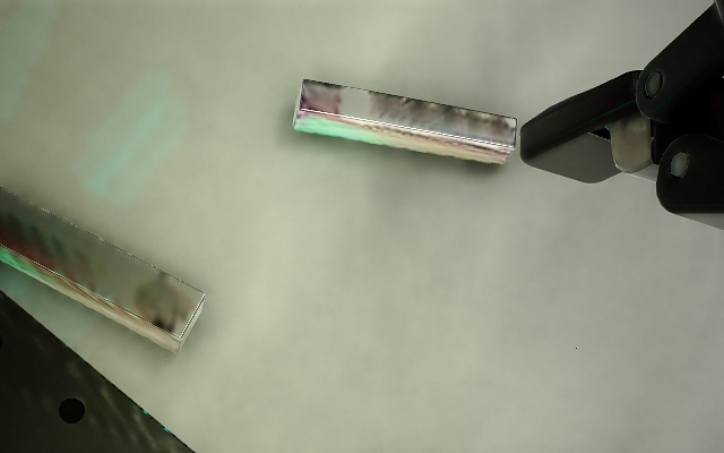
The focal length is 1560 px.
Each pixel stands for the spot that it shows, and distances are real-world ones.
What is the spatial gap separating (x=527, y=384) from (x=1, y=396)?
0.129 meters

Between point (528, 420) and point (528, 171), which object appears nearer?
point (528, 420)

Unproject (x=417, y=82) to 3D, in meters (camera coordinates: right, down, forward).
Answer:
(0.015, -0.039, 0.419)

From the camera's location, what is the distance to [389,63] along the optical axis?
419mm

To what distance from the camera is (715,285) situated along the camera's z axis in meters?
0.413

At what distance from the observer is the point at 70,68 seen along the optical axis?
15.80 inches

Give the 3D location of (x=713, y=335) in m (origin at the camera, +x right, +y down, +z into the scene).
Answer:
(0.092, 0.029, 0.408)

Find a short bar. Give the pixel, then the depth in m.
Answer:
(463, 131), 0.402 m

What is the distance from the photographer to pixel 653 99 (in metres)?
0.283

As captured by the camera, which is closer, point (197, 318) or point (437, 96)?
point (197, 318)

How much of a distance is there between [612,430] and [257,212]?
0.345 feet

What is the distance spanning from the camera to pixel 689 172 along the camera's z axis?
269 mm

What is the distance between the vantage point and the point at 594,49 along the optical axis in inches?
17.06

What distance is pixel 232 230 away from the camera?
0.393 metres

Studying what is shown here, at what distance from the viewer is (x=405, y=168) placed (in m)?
0.409

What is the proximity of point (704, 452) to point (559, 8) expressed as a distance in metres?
0.129

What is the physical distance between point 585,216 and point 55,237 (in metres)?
0.139

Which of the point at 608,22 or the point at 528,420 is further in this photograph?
the point at 608,22
